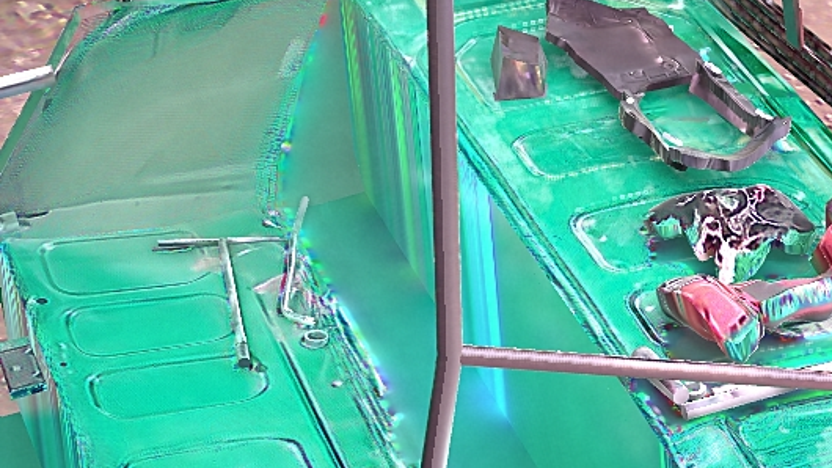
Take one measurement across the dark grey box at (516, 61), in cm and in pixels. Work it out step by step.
True size ≈ 6.0 cm
Edge pixels: (491, 64), (547, 59)
Size in pixels = sqrt((547 - 491)^2 + (64 - 59)^2) = 56 px
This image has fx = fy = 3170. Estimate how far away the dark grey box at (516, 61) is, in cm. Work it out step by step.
Depth = focal length * true size / size in pixels = 3170 * 6.0 / 56 = 339.6 cm
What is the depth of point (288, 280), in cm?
359.4
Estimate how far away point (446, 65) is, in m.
2.409
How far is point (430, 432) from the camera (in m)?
2.547
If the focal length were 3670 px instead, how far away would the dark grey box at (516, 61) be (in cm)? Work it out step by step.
Depth = focal length * true size / size in pixels = 3670 * 6.0 / 56 = 393.2 cm
